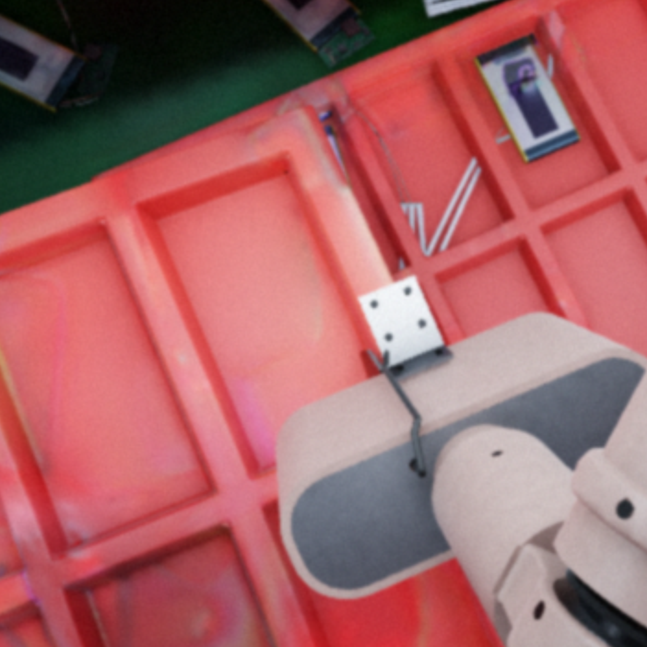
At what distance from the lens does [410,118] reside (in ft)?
2.96

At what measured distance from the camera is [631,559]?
19.2 cm

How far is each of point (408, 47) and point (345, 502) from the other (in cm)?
62.9

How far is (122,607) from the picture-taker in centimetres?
53.7

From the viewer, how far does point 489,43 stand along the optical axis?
903mm

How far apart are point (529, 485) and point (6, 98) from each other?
780mm

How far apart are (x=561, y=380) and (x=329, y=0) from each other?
0.66 meters

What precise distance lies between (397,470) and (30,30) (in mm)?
722

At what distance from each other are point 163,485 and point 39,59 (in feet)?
1.72

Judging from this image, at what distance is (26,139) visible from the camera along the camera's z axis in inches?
36.32

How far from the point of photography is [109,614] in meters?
0.54

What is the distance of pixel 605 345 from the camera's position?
1.165ft

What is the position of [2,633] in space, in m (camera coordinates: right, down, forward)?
(-0.168, 0.166, 0.541)

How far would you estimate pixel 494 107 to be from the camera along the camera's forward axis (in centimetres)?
89.9

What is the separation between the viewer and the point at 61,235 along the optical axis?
56.2 centimetres

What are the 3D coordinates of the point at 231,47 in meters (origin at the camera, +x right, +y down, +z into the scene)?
(-0.081, -0.252, 0.930)

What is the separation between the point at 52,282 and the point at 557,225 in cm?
46.5

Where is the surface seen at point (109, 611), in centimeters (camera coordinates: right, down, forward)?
(-11.3, 15.5, 53.7)
